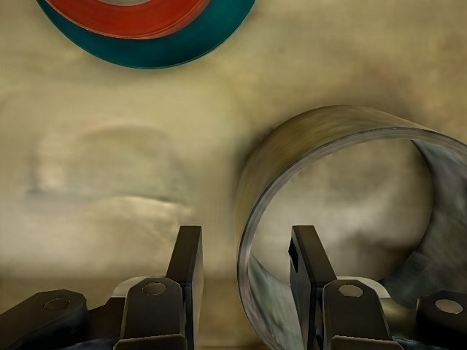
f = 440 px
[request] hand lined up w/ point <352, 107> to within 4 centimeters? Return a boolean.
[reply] false
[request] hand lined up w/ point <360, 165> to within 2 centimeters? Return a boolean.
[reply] false
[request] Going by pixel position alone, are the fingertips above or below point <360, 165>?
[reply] below
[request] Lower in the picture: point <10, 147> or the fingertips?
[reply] the fingertips
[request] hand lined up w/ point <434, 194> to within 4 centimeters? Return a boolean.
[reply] false
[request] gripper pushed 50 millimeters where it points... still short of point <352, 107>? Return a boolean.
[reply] false
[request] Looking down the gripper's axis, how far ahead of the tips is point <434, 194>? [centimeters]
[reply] 3 centimeters
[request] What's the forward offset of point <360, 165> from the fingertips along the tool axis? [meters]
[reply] 0.03 meters
